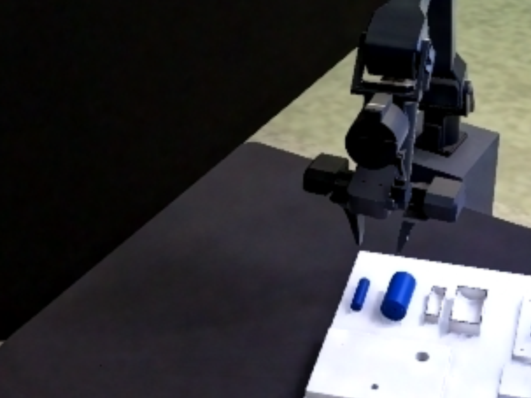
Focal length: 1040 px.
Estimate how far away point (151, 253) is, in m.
1.38
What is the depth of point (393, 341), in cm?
123.3
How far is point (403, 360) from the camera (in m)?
1.21
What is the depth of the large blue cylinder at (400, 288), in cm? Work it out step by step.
Actual size ~ 6.4 cm
Endpoints: (390, 318), (407, 272)
Apparent size = sqrt((407 - 390)**2 + (318 - 272)**2) = 49 px
Distance = focal length * actual size / apparent size = 1040 * 6.4 / 49 = 135.8 cm
